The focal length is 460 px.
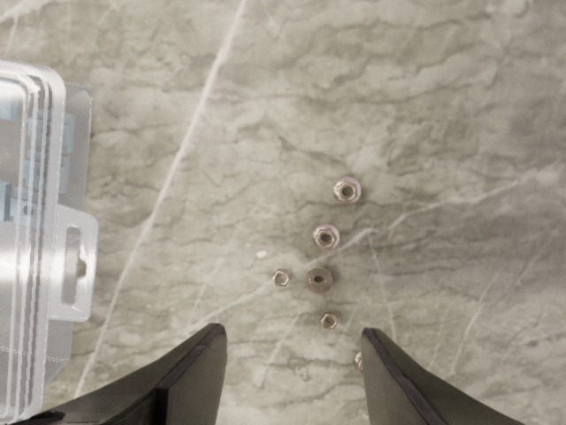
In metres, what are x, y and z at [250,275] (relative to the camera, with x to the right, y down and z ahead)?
(-0.014, 0.027, 0.199)

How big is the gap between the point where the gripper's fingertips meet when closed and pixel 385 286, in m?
0.07

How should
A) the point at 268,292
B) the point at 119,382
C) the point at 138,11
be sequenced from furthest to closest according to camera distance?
the point at 268,292 > the point at 138,11 > the point at 119,382

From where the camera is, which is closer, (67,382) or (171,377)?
(171,377)

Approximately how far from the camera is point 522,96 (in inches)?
6.93

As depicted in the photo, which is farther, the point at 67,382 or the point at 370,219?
the point at 67,382

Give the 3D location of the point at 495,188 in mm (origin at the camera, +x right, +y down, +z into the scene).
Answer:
(85, -10, 184)

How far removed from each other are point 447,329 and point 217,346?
0.11 metres

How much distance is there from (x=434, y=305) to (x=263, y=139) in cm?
10.1

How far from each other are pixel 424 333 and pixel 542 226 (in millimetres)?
66

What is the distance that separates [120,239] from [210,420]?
100mm

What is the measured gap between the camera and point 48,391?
21.9 centimetres

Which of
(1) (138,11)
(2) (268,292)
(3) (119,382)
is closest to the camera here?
(3) (119,382)

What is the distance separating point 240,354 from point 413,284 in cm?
8.3

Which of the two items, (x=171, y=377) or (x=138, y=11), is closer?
(x=171, y=377)

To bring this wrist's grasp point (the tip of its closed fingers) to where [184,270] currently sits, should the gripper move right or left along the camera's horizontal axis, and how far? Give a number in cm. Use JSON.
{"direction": "left", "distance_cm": 4.6}

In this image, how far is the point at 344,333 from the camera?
0.663ft

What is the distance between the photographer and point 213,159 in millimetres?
189

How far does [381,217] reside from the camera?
19.0cm

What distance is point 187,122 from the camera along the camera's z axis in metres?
0.19

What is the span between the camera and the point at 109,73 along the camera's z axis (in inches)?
7.26

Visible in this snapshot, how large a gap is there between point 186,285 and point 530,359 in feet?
0.50

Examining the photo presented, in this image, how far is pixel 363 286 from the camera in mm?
197

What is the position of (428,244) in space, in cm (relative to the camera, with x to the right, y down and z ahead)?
(6.0, 1.3, 19.1)

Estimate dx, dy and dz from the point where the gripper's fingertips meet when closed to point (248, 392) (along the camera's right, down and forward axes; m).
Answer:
(-0.019, 0.050, 0.071)

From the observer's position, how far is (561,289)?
0.19 metres

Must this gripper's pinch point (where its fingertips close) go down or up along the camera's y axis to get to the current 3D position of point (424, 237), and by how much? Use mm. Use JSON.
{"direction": "up", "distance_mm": 23}
